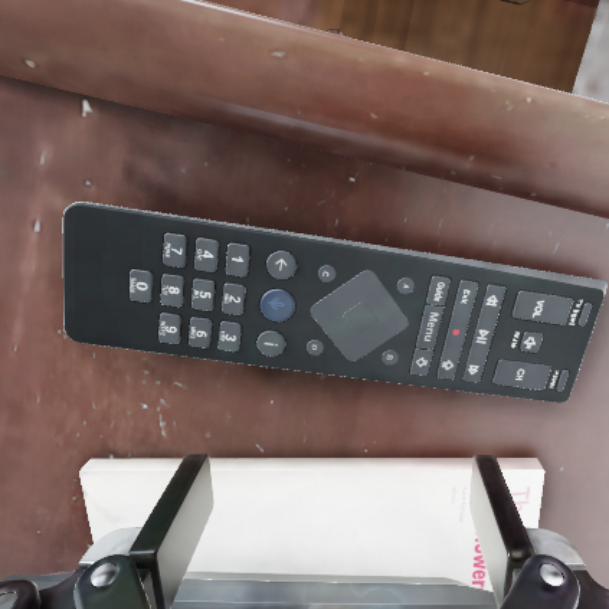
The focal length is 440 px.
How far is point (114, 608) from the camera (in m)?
0.090
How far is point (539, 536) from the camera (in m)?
0.113
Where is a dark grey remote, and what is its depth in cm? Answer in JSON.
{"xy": [347, 317], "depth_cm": 14.3}
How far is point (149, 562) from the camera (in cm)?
10.6
